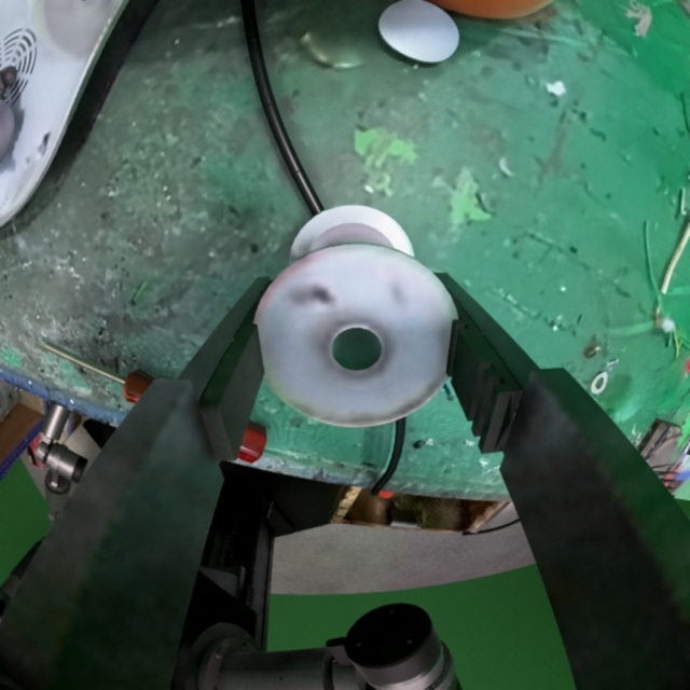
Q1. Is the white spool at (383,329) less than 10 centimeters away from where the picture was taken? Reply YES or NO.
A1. YES.

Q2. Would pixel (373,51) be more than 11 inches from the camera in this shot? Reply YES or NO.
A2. NO.

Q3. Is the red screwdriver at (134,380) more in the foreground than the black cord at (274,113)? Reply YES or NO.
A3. NO.

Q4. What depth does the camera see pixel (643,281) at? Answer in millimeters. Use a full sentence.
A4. The distance from the camera to pixel (643,281) is 190 millimeters.

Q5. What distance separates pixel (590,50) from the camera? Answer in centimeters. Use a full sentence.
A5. In this image, the depth of pixel (590,50) is roughly 12.3 centimeters.

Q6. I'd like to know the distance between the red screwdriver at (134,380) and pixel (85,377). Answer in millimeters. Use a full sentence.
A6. A string stretched from the red screwdriver at (134,380) to pixel (85,377) would measure 56 millimeters.

